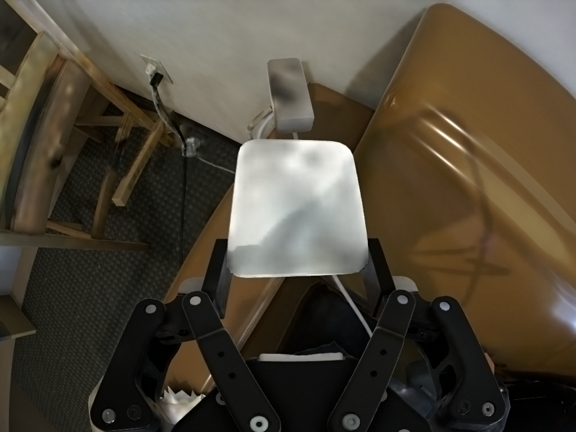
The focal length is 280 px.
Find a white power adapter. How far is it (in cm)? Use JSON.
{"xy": [277, 211], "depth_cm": 14.4}
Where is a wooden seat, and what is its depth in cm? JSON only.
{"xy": [53, 103], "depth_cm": 42.3}
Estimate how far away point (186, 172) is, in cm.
101.5
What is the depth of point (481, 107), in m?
0.128
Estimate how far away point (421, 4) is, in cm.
16.6
